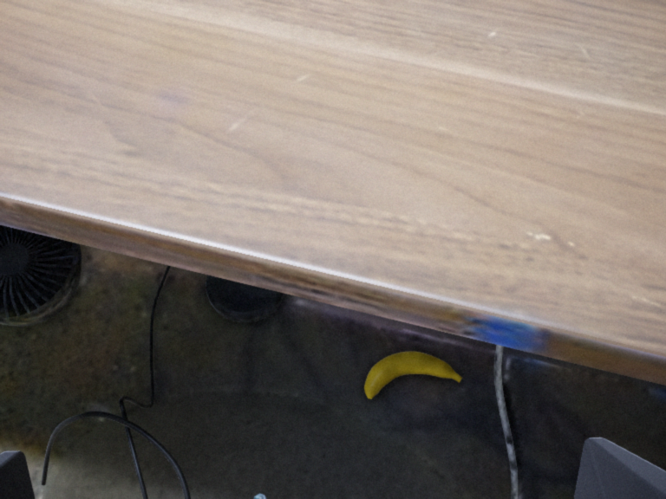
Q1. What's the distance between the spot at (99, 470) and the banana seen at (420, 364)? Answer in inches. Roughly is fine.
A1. Around 21 in.

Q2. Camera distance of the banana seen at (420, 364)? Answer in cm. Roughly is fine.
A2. It's roughly 111 cm from the lens.

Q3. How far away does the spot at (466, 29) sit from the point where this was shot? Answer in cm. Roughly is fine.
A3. 30 cm.

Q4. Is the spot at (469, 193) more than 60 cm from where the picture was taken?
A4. Nope

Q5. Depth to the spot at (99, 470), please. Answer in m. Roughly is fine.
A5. Somewhere near 1.04 m.

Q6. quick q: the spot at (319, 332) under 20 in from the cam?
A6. Nope

